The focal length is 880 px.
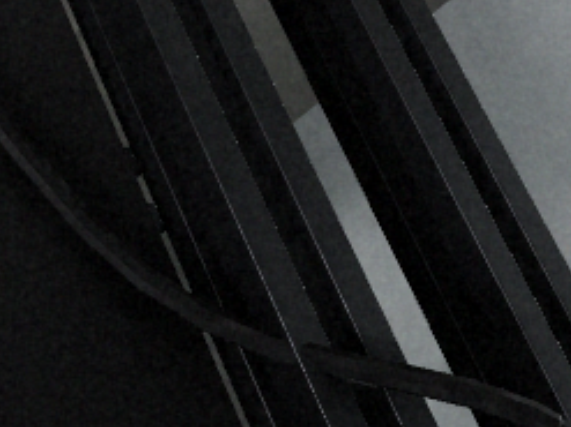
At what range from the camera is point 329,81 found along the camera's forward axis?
0.276 meters

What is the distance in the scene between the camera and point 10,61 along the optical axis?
21.6 cm

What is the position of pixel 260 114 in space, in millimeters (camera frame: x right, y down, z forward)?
(-7, -25, 224)

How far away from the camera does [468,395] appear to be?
200mm

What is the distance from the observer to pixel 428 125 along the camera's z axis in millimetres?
259

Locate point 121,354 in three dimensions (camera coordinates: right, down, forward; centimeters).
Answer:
(-3.9, 3.3, 20.4)

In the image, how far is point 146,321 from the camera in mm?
211

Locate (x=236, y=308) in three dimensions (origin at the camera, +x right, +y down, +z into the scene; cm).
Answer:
(-1.3, 2.4, 22.2)

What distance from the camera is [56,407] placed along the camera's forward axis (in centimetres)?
19.0

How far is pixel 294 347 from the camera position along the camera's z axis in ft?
0.669

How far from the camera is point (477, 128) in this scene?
0.887ft

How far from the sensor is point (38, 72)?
0.720 ft
